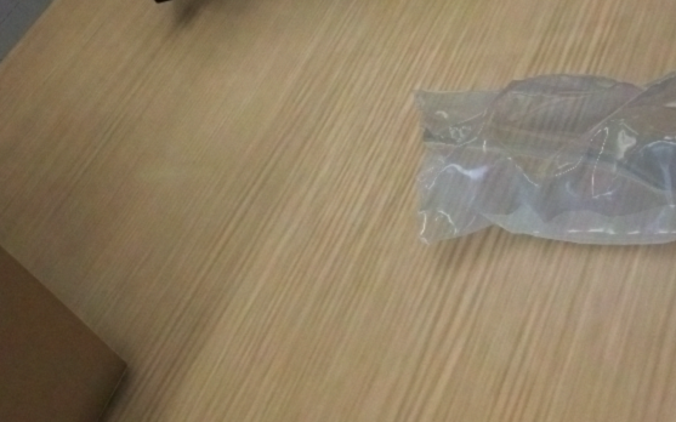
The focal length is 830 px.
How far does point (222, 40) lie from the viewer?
0.558 meters

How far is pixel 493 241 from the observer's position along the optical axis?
39.6 centimetres

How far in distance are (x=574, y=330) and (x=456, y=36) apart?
20.5 centimetres

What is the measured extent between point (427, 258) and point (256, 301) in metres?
0.089

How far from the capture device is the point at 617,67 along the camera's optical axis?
0.435 metres

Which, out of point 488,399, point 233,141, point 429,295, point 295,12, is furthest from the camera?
point 295,12

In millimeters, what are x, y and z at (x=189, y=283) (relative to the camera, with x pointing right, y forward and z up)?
(-78, 441, -38)

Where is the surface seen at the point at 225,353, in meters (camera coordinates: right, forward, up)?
(-0.055, 0.407, -0.069)

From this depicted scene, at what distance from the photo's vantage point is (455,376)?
362 mm

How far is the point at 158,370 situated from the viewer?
0.414 metres

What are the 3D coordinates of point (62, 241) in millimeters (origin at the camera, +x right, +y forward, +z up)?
(-162, 490, -18)

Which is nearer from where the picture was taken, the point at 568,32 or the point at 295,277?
the point at 295,277

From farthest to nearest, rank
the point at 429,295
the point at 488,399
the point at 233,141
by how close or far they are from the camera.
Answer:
1. the point at 233,141
2. the point at 429,295
3. the point at 488,399

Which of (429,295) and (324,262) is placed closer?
(429,295)

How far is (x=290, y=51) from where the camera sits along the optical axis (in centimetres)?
52.8

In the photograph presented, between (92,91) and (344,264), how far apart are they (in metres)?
0.255

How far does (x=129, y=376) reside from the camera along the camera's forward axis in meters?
0.417

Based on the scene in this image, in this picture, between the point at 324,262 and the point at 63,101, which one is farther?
the point at 63,101

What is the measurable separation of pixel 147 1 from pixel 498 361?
39.9cm

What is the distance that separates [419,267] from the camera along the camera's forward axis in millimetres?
401

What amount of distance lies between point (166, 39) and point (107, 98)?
2.37 inches

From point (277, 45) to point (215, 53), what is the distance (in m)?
0.045

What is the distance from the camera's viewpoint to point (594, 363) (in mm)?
345
